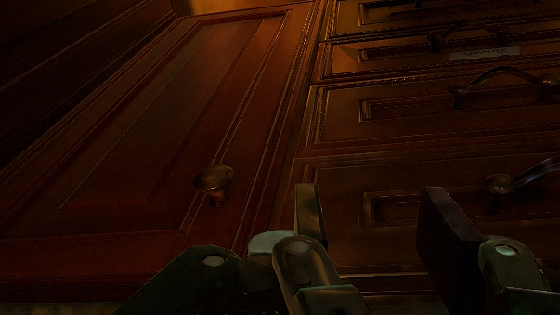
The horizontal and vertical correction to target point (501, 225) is eleven centimetres right and eight centimetres down.
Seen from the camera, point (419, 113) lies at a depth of forty-nine centimetres.
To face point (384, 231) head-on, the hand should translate four centimetres right and nine centimetres down.
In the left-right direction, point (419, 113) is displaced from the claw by ten centimetres right.
